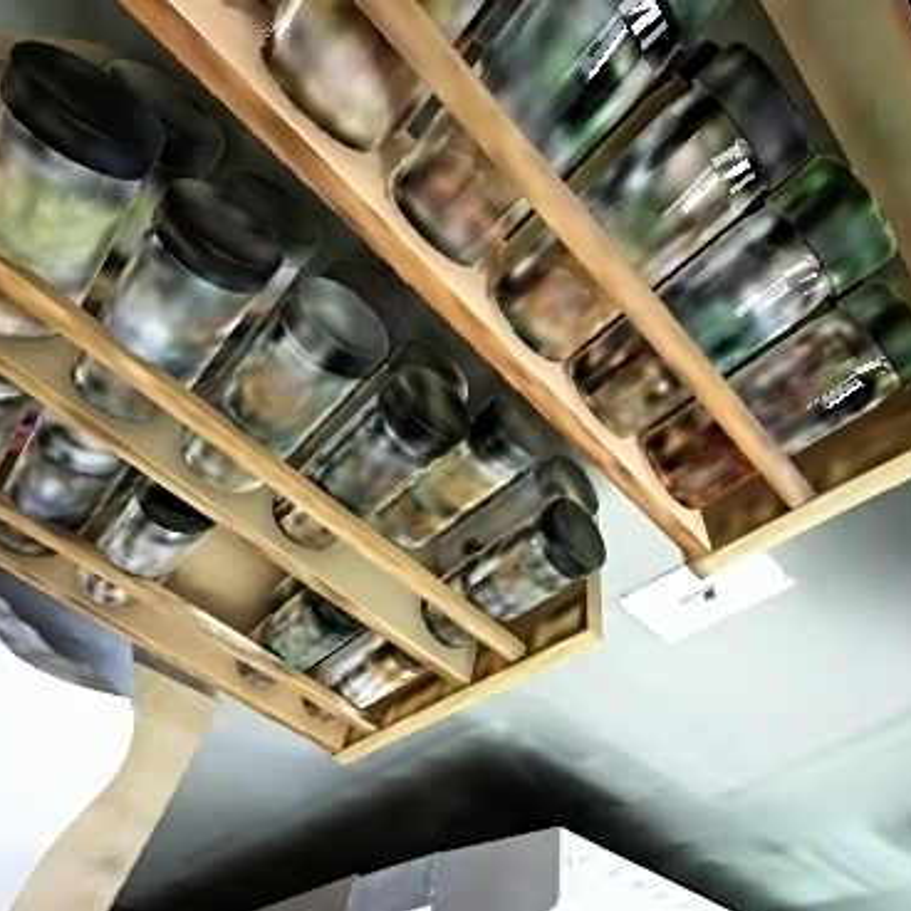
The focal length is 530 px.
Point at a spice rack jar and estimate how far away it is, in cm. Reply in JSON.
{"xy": [85, 125], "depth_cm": 16.4}
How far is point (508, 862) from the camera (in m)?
0.42
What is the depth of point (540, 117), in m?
0.15
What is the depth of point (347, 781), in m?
0.64
